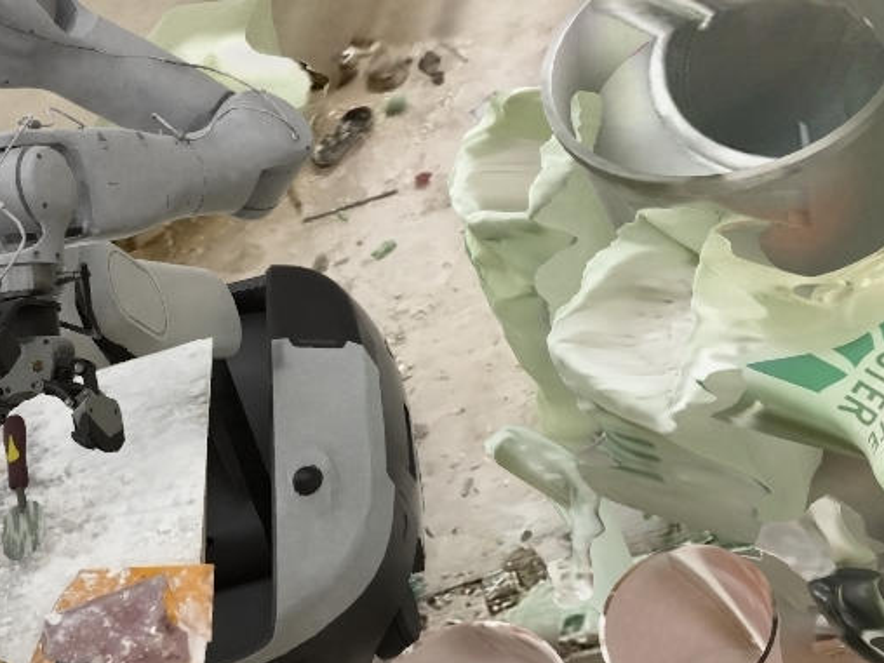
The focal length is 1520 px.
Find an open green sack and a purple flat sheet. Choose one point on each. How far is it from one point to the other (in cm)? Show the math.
Open green sack: at (627, 314), depth ≈ 207.9 cm
Purple flat sheet: at (124, 646), depth ≈ 153.4 cm
Difference in the image plane ≈ 65.8 cm
Depth difference = 207.9 - 153.4 = 54.5 cm
Straight-line distance = √(difference in the image plane² + depth difference²) = √(65.8² + 54.5²) = 85.4 cm
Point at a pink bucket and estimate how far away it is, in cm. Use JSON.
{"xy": [691, 641], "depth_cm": 214.5}
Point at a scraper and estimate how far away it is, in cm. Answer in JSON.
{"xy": [16, 538], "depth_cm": 166.1}
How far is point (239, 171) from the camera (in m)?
1.521
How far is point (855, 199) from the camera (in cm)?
213.2
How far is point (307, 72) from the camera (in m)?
3.238
